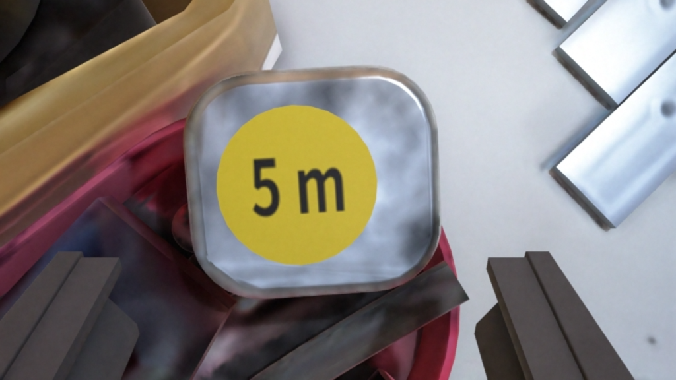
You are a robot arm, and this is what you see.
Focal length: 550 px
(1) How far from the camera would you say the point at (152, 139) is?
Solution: ~15.9 cm
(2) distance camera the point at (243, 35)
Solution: ~15.8 cm
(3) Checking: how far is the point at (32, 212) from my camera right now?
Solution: ~16.8 cm
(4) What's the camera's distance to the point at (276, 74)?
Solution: ~12.8 cm
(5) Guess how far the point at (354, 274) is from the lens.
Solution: ~13.1 cm
